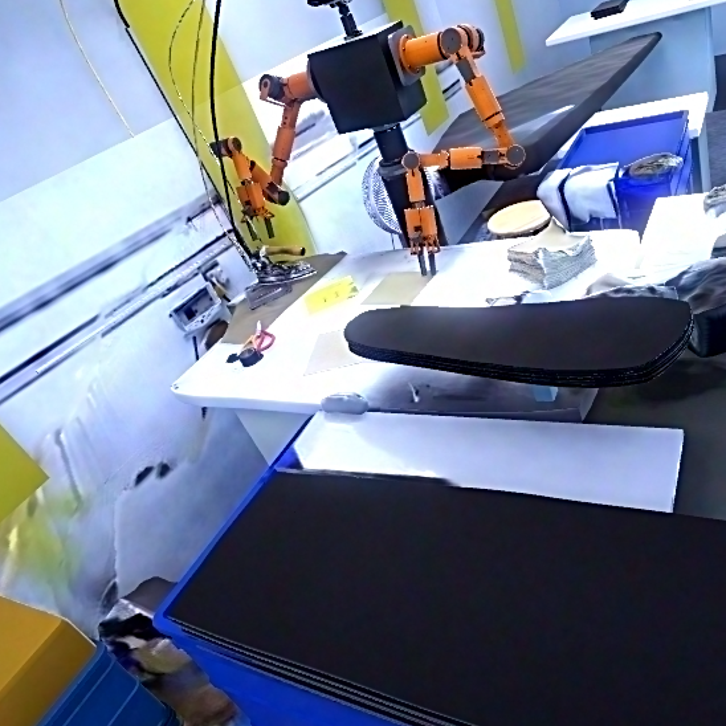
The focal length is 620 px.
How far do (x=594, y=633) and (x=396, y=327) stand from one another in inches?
30.10

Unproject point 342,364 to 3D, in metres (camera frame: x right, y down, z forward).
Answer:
(-0.042, 0.002, 1.646)

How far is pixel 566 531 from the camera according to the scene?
2.890ft

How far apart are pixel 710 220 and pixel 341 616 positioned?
1.432m

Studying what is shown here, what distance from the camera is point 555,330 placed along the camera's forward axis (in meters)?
1.119

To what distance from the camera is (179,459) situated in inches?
90.83

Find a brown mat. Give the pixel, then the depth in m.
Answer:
(249, 322), 2.092 m

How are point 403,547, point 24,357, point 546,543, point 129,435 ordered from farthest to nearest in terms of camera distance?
1. point 129,435
2. point 24,357
3. point 403,547
4. point 546,543

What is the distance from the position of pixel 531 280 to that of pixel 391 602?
0.993 meters

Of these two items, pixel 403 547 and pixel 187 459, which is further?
pixel 187 459

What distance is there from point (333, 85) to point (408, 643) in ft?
5.719

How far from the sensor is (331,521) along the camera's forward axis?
1.098m

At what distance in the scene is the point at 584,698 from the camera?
70.0cm

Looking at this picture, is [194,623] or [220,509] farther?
[220,509]

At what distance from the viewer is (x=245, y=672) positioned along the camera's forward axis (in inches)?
42.97

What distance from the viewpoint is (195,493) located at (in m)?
2.359

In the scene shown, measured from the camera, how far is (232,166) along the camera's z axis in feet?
8.147

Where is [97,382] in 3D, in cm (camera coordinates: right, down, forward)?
(-80.8, 5.3, 207.6)
